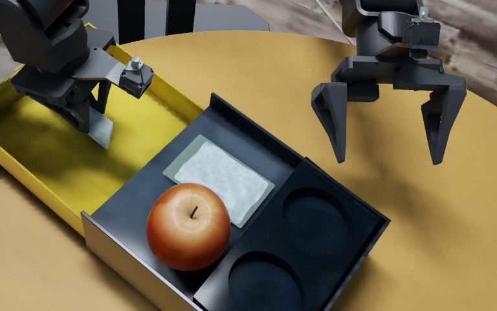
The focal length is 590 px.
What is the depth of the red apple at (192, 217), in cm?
54.3
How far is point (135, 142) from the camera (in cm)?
70.5
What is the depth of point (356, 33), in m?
0.628
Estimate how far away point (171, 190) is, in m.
0.545
